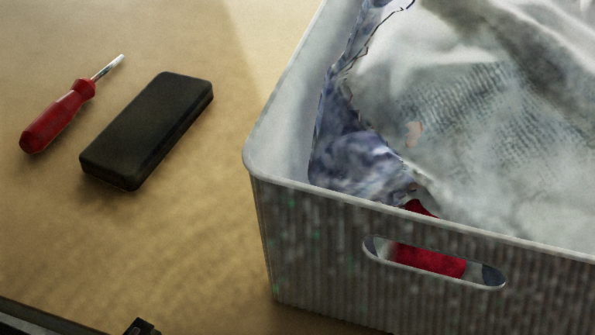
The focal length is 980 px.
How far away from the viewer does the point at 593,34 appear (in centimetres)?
77.3

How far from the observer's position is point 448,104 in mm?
735

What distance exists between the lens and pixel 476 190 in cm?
71.1

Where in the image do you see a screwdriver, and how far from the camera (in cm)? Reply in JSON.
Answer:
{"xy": [44, 123], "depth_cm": 90.7}

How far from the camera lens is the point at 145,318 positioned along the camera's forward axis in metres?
0.78

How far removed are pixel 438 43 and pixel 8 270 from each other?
40.3 centimetres

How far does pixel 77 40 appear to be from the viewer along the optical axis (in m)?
1.02

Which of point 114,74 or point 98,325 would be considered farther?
point 114,74

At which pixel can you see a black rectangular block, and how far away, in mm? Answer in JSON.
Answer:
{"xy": [108, 160], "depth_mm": 874}

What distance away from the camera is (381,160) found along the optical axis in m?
0.72

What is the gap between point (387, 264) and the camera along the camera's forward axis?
2.261 ft

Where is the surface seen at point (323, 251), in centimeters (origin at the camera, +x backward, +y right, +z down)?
(-70.8, 1.9, 6.1)

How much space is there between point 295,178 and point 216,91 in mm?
199

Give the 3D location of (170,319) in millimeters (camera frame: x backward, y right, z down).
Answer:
(-782, -102, 122)

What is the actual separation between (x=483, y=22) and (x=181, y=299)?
0.33m

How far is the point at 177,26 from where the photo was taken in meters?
1.03

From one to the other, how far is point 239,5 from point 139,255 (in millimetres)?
340

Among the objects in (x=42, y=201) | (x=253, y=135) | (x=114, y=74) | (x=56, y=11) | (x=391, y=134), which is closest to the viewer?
(x=253, y=135)

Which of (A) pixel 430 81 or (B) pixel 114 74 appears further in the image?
(B) pixel 114 74
